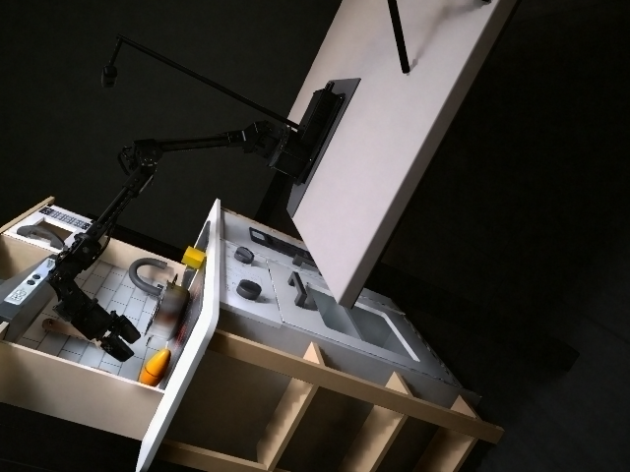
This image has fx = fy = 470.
greater camera distance (the surface at column 354, row 27, the carrot at pixel column 160, row 367): the surface at column 354, row 27
the carrot at pixel column 160, row 367 → the silver pot at pixel column 170, row 300 length: 140 millimeters
viewer distance to the silver pot at pixel column 170, row 300: 915 millimeters
nearer the camera, the surface at column 569, row 63 or the surface at column 372, row 62: the surface at column 372, row 62
the oven door at pixel column 392, row 334 behind the surface at column 453, row 466 (depth): 198 millimeters
far object the yellow block at pixel column 192, row 257 vs the surface at column 533, row 51: the surface at column 533, row 51
line length the surface at column 372, row 62 to the yellow block at pixel column 192, row 257: 541 millimeters
